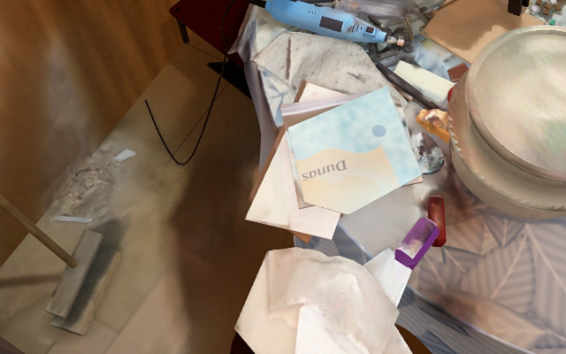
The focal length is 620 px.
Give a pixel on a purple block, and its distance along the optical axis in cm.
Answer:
[426, 235], 82.4 cm

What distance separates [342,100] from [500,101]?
0.749 feet

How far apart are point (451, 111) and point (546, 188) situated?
0.161 metres

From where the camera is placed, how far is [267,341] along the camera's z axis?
81.1cm

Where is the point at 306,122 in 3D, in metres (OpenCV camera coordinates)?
(0.034, -0.079, 0.898)

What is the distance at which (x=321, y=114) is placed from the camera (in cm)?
90.3

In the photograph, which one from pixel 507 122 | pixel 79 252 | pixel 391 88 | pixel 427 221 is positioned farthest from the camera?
pixel 79 252

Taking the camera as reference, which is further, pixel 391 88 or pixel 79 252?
pixel 79 252

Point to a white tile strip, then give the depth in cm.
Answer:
(416, 76), 97.9 cm

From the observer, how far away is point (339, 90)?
3.126 feet

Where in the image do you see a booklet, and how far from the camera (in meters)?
[349, 152], 0.875 meters

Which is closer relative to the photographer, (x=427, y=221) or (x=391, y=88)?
(x=427, y=221)

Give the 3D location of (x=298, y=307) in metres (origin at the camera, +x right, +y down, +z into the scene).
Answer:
(0.021, 0.174, 0.828)

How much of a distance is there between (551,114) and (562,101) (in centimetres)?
2.6

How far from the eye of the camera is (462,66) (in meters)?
0.983

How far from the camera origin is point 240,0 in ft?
5.695

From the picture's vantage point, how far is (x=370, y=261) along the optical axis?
84.0 centimetres

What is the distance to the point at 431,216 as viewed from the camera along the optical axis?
0.861 m

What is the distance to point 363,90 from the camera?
37.37 inches

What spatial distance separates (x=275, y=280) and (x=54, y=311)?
3.063 feet

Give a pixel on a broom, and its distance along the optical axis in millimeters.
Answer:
(86, 285), 1616 millimeters

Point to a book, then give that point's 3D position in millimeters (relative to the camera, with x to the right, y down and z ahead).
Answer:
(299,111), at (24, -96, 914)
